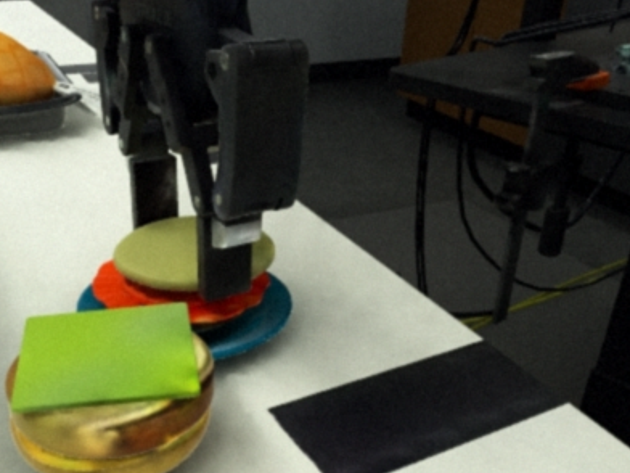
Along the camera's viewing axis, the green square slice @ x=52, y=362 is 22.3 cm out.
Along the camera's viewing axis, the yellow burger slice @ x=29, y=446 is 21.1 cm out.
Along the camera's viewing axis, the pale green disc @ x=150, y=246 is 31.6 cm out.
Along the camera's viewing axis, point x=359, y=414 is 27.5 cm out.
Along the camera's viewing axis, point x=58, y=197 is 46.1 cm out.
Along the camera's viewing axis, point x=246, y=280 is 29.3 cm out.
